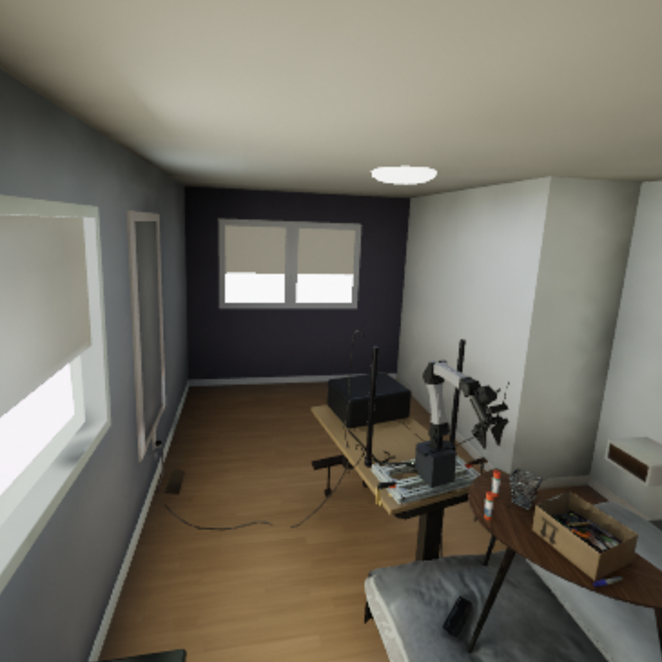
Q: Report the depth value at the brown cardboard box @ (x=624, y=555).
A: about 4.6ft
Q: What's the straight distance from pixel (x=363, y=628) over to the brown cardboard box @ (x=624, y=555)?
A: about 4.5ft
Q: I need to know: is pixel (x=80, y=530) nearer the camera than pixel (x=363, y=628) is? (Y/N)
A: Y
